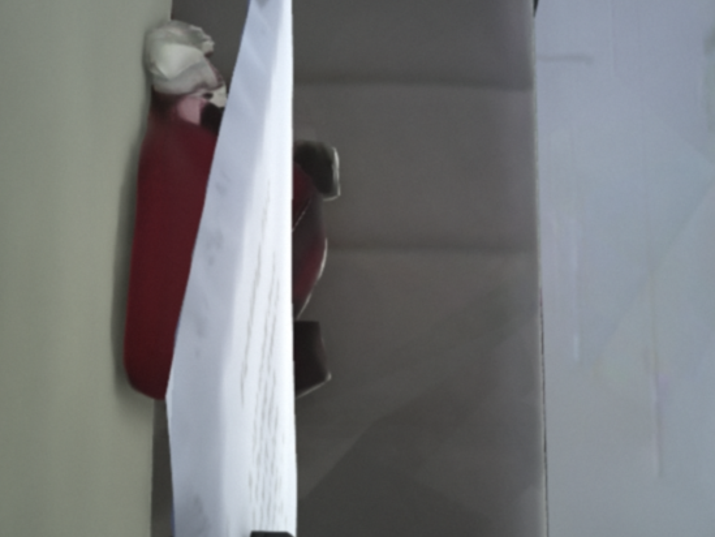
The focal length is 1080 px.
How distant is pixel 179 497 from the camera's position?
11.6cm

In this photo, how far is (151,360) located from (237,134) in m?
0.669

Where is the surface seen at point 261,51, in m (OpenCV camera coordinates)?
(-0.015, -0.034, 0.171)

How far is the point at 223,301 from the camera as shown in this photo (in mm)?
131

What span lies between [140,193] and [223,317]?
74.7 centimetres

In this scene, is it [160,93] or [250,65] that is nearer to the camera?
[250,65]

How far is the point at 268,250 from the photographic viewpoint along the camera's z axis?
19.2 centimetres

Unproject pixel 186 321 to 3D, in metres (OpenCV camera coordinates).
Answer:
(-0.019, 0.006, 0.118)

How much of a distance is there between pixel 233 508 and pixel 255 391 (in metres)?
0.036

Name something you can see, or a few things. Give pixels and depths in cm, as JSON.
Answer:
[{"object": "paper", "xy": [235, 282], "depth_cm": 13.7}]

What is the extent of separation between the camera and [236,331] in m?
0.141

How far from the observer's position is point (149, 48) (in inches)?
35.44

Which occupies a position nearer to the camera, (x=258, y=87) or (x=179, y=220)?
(x=258, y=87)

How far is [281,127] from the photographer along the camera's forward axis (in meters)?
0.211

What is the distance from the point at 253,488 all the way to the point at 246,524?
1.3cm

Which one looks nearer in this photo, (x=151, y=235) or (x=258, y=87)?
(x=258, y=87)

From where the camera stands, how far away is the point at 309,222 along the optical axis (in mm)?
911

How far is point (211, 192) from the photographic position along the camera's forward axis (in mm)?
136
